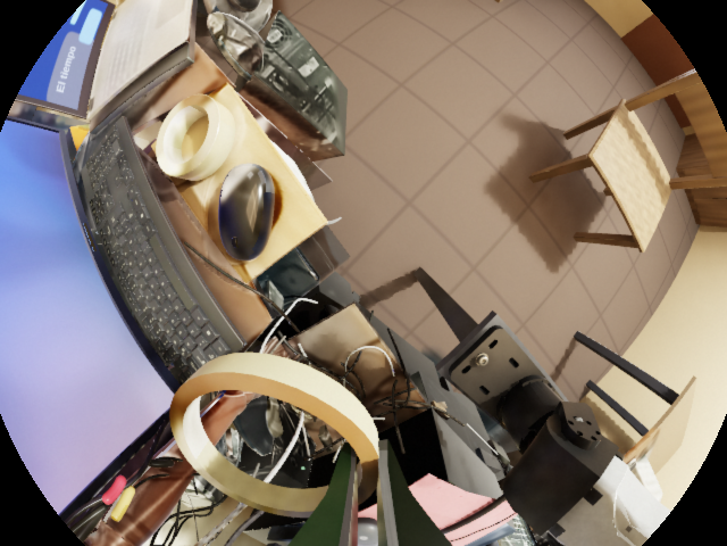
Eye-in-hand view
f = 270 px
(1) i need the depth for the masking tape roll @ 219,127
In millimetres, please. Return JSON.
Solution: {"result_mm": 243}
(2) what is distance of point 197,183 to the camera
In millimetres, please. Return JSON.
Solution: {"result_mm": 292}
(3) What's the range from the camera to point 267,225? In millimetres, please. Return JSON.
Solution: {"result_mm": 274}
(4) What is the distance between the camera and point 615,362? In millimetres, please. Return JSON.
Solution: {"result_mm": 764}
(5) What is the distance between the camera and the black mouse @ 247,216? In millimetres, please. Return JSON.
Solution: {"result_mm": 257}
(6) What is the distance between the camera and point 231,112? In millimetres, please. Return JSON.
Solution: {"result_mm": 274}
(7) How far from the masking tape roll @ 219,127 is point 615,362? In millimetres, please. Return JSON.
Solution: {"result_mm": 1482}
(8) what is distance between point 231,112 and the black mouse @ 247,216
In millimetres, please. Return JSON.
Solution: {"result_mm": 158}
